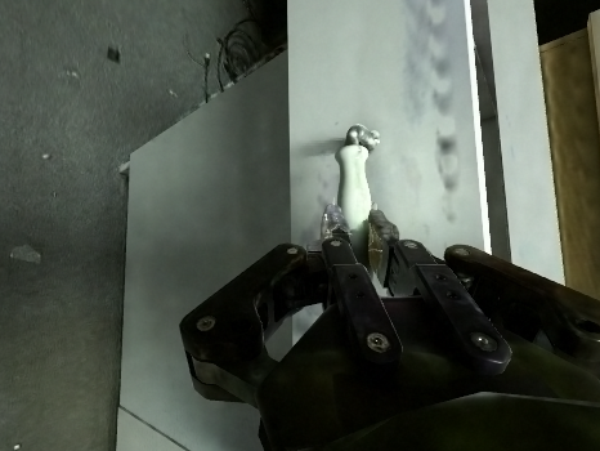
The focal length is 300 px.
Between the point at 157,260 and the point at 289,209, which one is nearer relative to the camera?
the point at 289,209

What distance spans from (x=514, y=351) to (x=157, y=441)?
26.47 inches

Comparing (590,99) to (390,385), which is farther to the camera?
(590,99)

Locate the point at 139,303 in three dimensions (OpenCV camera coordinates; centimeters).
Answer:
(-35.8, 17.4, 64.1)

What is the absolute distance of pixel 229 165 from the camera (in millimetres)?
494

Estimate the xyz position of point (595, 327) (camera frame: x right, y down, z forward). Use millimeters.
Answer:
(82, 29, 86)

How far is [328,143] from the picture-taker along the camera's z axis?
22.0cm

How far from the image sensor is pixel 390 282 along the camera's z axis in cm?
13.3

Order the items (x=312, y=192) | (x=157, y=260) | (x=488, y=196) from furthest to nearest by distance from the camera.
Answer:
(x=157, y=260)
(x=488, y=196)
(x=312, y=192)

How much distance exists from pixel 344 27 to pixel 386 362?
0.23 m

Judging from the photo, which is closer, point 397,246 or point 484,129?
point 397,246

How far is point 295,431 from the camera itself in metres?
0.06

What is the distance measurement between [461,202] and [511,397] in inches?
5.44

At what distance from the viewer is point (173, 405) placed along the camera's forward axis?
516 millimetres

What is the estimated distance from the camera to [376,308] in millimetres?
83

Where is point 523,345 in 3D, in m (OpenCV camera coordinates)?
(0.059, 0.032, 0.081)

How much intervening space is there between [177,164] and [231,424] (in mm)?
476

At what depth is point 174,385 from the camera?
0.52m

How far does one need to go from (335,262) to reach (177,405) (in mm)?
556

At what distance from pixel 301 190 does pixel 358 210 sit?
7.8 centimetres

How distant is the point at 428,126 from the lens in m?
0.18

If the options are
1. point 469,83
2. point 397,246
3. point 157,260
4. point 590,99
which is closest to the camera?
point 397,246

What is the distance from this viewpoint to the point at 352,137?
0.17m
